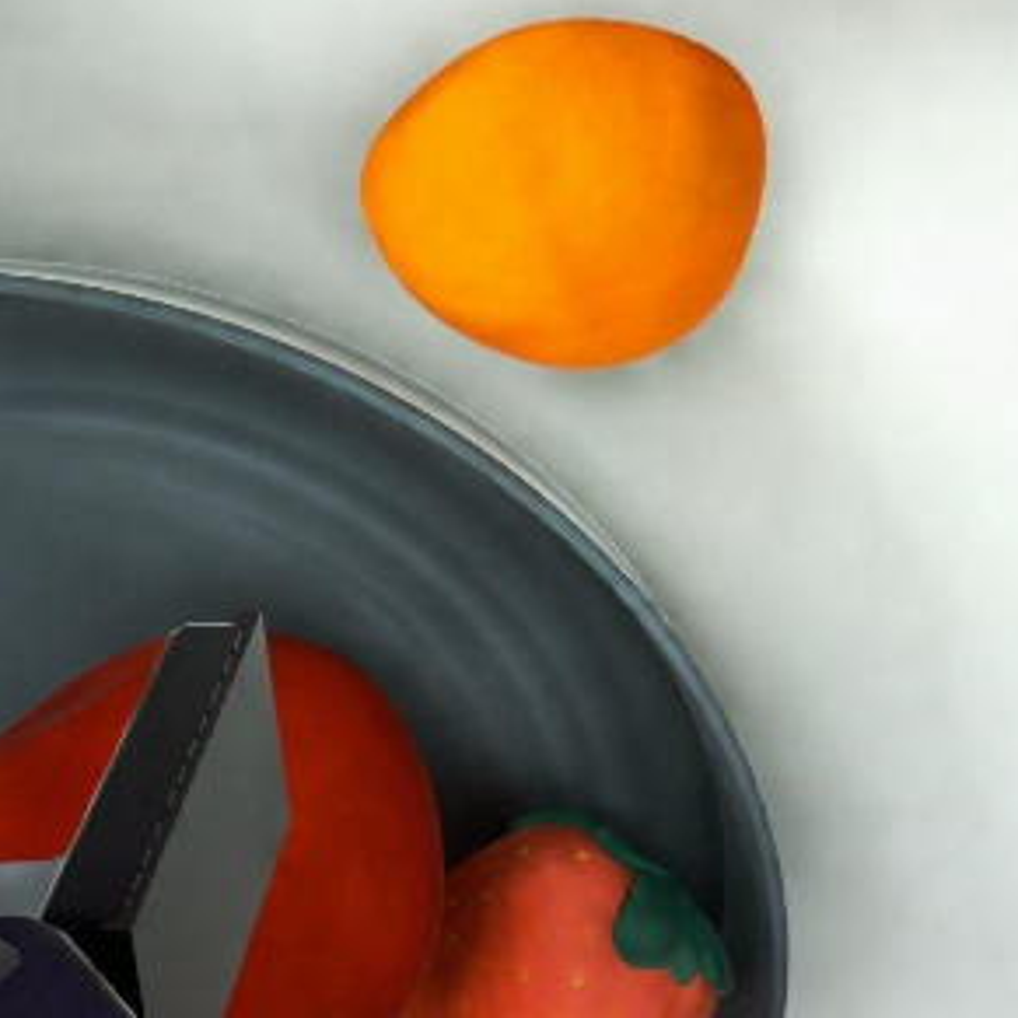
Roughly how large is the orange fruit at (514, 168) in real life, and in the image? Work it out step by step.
True size ≈ 5.4 cm
Opposite edges: (384, 125), (748, 247)
Size in the image = √((748 − 384)² + (247 − 125)²) = 384 px
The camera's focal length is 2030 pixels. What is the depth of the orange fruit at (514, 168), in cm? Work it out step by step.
Depth = focal length × true size ÷ size in the image = 2030 × 5.4 ÷ 384 = 28.5 cm
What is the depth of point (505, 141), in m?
0.270
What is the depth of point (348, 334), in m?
0.331
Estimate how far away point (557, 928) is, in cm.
32.0
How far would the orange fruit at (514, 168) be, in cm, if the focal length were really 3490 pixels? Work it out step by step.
Depth = focal length × true size ÷ size in the image = 3490 × 5.4 ÷ 384 = 49.1 cm
